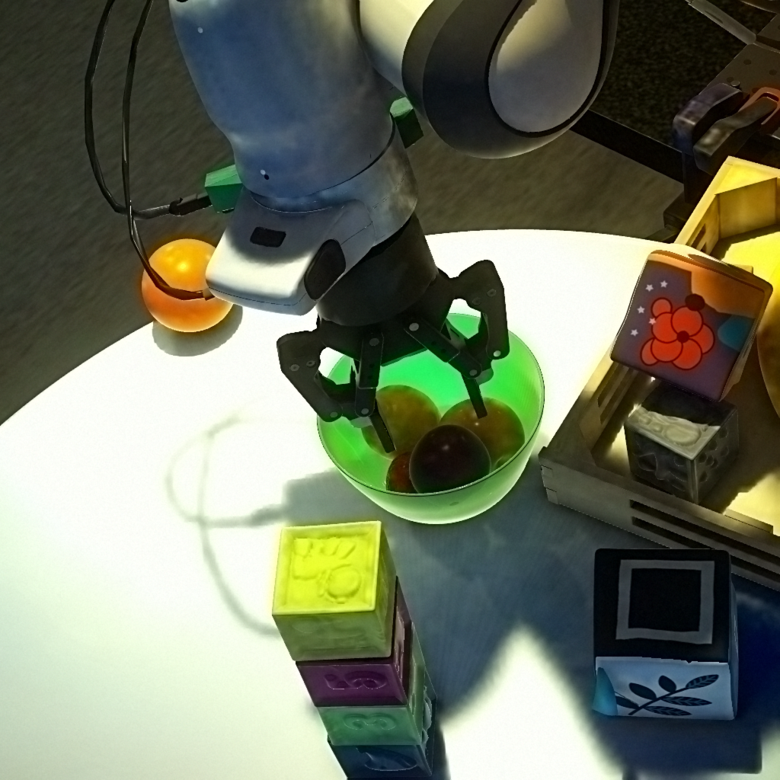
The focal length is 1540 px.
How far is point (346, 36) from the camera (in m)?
0.771
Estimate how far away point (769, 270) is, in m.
1.138
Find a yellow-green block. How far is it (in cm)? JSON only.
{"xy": [324, 569], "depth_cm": 80.5}
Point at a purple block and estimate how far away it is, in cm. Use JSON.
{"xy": [377, 672], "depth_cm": 84.1}
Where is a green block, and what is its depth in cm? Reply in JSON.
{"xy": [405, 729], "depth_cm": 90.0}
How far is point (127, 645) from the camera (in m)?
1.049
